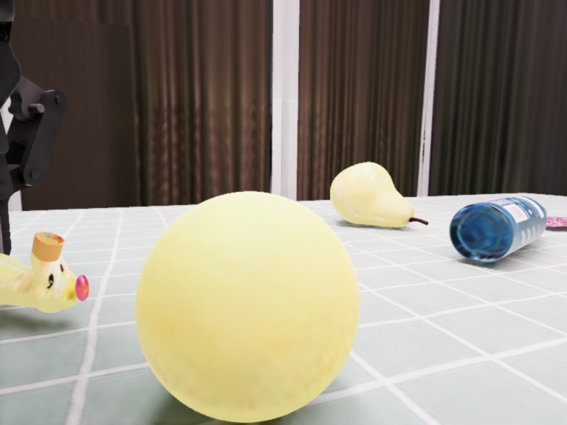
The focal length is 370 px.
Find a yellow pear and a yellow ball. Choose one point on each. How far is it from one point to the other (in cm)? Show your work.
Yellow pear: at (371, 183), depth: about 39.6 cm
Yellow ball: at (218, 304), depth: about 7.8 cm
Gap across the image: about 11.9 cm
Depth gap = 39.6 - 7.8 = 31.8 cm
Total distance = sqrt(gap across the image^2 + depth gap^2) = sqrt(11.9^2 + 31.8^2) = 34.0 cm
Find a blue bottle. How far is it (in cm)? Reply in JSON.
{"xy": [501, 235], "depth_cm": 24.9}
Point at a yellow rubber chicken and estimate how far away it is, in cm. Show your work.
Position in the image: (47, 295)
Edge pixels: (44, 231), (44, 312)
Size in the image = 312 - 231 = 81 px
Real size: about 3.3 cm
Depth = focal length * real size / size in the image = 370 * 3.3 / 81 = 15.1 cm
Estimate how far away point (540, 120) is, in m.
0.92
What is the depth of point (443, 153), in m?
1.01
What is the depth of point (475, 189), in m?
0.99
